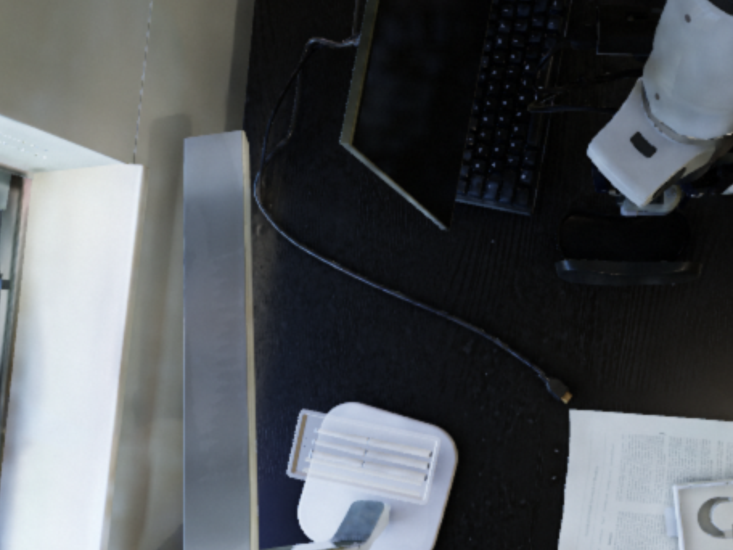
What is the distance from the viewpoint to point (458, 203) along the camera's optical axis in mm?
884

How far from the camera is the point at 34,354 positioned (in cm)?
95.5

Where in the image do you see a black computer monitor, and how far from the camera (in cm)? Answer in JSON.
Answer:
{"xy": [415, 129], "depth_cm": 61.5}

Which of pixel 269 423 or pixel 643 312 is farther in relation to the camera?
pixel 269 423

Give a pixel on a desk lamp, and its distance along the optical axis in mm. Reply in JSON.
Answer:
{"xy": [389, 526], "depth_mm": 858}

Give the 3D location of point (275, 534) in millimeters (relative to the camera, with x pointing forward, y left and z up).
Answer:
(907, 110, -331)

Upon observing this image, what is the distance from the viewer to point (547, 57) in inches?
23.30

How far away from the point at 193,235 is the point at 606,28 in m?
0.366

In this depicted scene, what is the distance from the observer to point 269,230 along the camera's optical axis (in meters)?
0.945

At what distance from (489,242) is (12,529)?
680mm

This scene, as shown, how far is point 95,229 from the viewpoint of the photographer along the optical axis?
0.948 meters

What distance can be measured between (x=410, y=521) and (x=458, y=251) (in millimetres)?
343

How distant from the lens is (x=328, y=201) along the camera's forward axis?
0.928 m

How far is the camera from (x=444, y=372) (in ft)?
2.850

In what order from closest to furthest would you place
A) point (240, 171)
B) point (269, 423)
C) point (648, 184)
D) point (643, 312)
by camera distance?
point (648, 184)
point (240, 171)
point (643, 312)
point (269, 423)

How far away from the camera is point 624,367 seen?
2.655 feet

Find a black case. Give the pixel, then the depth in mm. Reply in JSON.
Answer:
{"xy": [637, 238], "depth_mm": 817}

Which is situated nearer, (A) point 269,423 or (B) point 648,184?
(B) point 648,184

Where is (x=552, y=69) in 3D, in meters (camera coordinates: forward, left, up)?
(0.839, -0.227, 0.249)

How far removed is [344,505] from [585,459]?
30.7 cm
